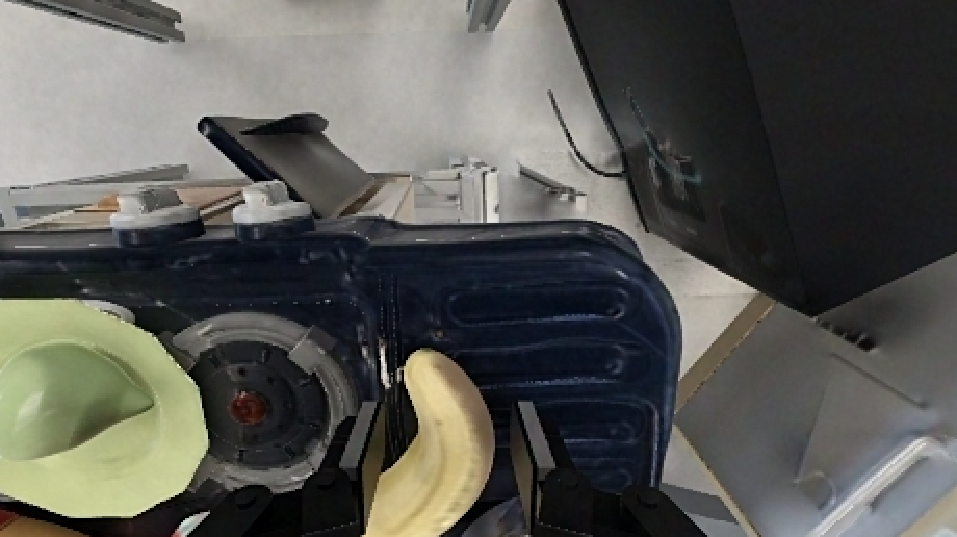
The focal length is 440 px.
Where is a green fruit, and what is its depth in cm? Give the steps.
Position in the image: (84, 398)
Edges: (27, 349), (77, 447)
Apparent size = sqrt((77 - 27)**2 + (447 - 349)**2) = 110 px
True size ~ 3.5 cm
Distance = focal length * true size / apparent size = 440 * 3.5 / 110 = 14.0 cm
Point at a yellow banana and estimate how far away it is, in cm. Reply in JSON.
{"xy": [454, 475], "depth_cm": 15.6}
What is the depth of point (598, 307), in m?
0.17
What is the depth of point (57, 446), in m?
0.14
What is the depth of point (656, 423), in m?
0.19
